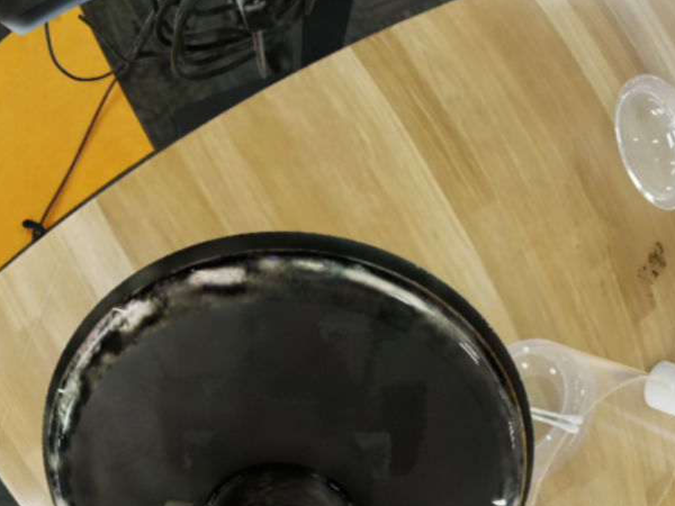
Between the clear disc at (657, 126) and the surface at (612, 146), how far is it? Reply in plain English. distance from the surface at (612, 146) to the clear disc at (657, 126) is roughly 3.8cm
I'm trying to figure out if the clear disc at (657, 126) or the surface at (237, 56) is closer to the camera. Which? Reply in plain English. Between the clear disc at (657, 126) and the surface at (237, 56), the lens is nearest to the clear disc at (657, 126).
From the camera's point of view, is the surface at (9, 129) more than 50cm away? yes
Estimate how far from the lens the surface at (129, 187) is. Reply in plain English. Judging by eye, the surface at (129, 187) is 20.6cm from the camera.
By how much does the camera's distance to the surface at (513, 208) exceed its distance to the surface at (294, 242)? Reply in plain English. Measured from the camera, the surface at (513, 208) sits behind the surface at (294, 242) by 14.0cm.
